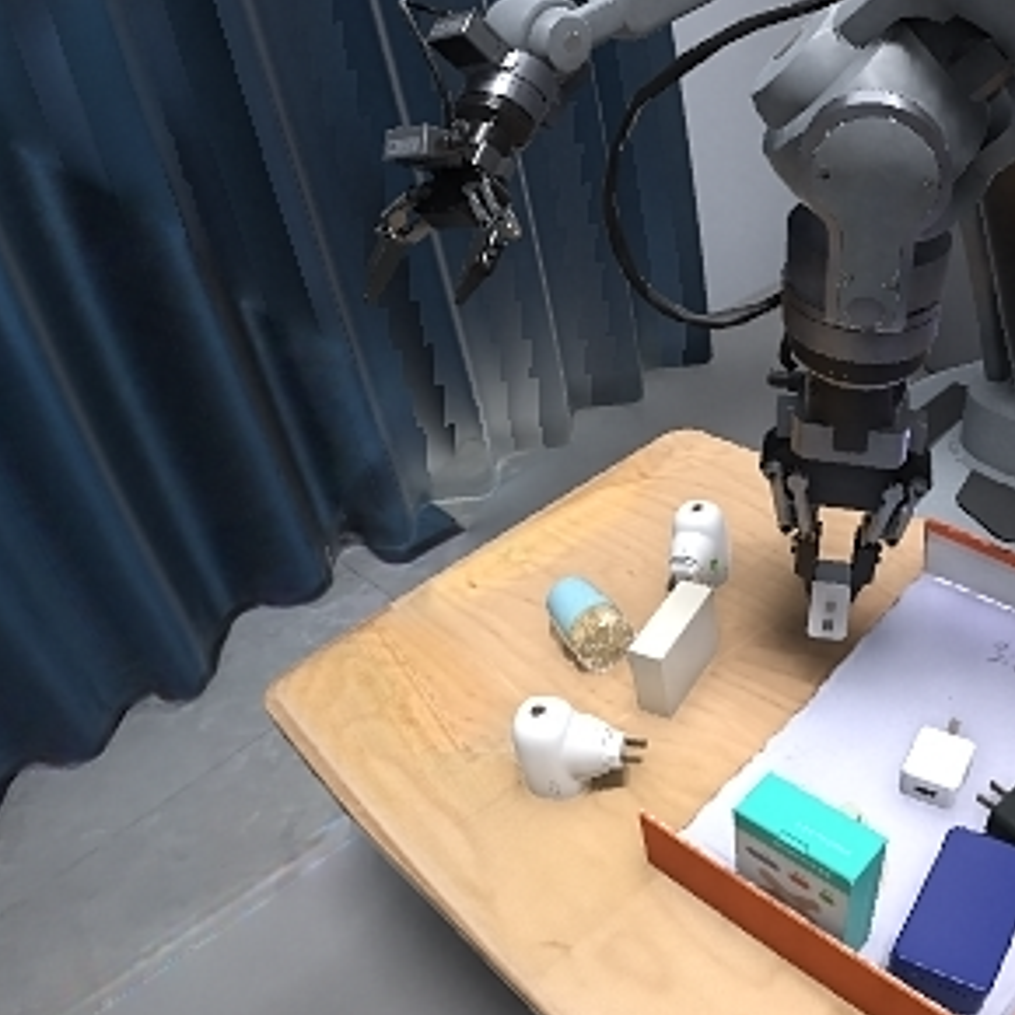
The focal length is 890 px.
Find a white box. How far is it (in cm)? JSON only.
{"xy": [670, 663], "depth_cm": 52.8}
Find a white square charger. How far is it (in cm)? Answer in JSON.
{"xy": [932, 750], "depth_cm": 45.2}
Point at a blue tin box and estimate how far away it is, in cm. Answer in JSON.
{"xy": [957, 918], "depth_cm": 36.7}
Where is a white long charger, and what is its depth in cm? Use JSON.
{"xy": [820, 621], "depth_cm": 50.8}
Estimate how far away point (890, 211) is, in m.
0.28
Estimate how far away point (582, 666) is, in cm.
60.7
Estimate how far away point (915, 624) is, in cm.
55.8
